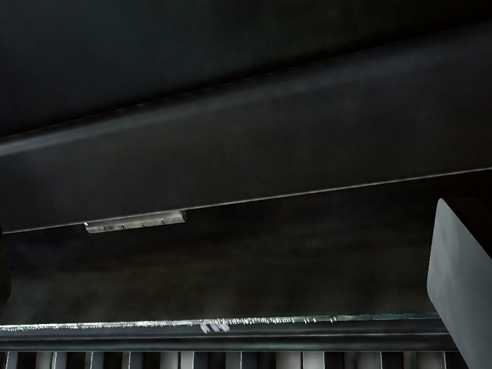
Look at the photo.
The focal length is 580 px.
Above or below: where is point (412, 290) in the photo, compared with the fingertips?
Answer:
Point (412, 290) appears below the fingertips in the photo.
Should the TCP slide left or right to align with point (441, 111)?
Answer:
Confirmed: right.
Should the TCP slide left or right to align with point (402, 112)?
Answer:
Confirmed: right.
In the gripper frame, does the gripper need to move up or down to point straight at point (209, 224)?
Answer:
Move the gripper down.
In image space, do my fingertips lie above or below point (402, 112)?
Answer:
In the picture, the fingertips are below point (402, 112).
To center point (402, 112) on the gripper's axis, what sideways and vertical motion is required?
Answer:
Move 4.3 centimetres right and 1.8 centimetres up.
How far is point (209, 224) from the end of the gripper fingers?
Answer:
About 6.5 centimetres.
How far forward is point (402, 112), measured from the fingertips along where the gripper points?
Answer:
2.0 centimetres.
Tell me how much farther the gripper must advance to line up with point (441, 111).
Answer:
Looks like 1.7 centimetres.
